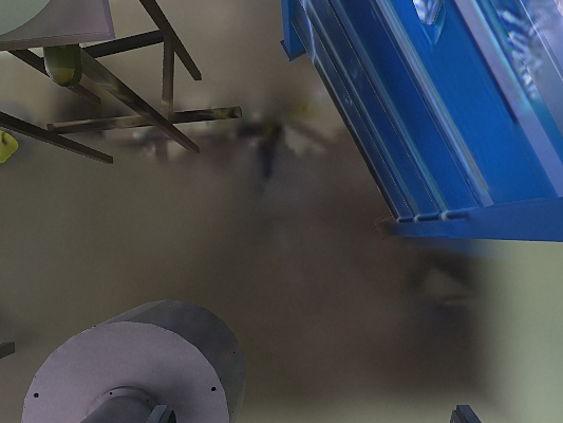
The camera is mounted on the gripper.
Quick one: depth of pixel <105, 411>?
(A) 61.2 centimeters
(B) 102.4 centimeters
(A)
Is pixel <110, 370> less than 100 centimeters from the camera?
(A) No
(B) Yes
(B)
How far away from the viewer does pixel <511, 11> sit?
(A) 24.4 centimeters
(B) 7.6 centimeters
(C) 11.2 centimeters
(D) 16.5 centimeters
(A)
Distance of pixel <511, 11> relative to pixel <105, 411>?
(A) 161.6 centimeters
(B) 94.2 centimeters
(B)
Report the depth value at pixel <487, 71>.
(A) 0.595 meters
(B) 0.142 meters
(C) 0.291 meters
(C)
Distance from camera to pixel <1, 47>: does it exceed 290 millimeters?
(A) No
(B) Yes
(B)
